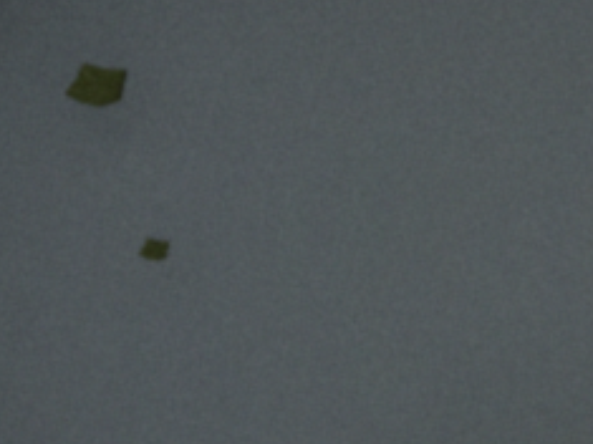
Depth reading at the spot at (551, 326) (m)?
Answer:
~0.195 metres
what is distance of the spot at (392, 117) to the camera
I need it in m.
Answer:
~0.207 metres
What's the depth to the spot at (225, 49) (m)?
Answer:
~0.211 metres
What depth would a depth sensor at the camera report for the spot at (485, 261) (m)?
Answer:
~0.198 metres
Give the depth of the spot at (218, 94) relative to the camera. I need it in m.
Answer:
~0.208 metres
